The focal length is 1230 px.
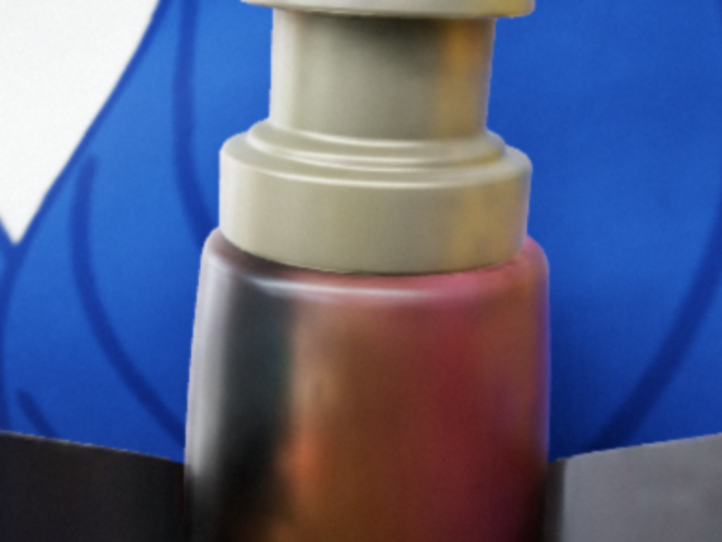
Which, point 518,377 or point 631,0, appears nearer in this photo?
point 518,377

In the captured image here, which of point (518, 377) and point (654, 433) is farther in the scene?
point (654, 433)

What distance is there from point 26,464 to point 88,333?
0.088 meters

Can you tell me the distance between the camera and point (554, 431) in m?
0.134

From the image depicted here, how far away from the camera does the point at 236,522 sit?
0.104 metres

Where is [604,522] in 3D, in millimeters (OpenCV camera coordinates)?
(18, 19, 91)

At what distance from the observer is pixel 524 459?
0.347 feet

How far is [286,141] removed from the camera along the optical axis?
10.1 cm

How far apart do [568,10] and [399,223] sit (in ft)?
0.227

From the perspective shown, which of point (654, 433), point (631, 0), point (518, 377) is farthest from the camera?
point (631, 0)

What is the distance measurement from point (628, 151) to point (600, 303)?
21mm

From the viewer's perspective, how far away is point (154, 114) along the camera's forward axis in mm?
167

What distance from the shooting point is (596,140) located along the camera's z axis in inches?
5.75

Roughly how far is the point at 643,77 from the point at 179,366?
0.066m

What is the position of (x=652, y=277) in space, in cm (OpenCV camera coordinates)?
(3.2, 0.1, 13.6)

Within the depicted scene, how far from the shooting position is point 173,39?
0.175 meters

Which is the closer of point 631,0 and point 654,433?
point 654,433

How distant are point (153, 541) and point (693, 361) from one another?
6.2 cm

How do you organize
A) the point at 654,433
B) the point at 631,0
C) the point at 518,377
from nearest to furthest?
the point at 518,377, the point at 654,433, the point at 631,0

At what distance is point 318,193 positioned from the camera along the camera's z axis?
0.097 metres

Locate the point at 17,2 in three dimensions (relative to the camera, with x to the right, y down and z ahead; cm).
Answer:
(-5.2, -4.1, 18.8)

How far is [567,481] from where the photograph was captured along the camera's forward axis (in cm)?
10.3

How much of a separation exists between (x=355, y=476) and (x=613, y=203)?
0.057 metres
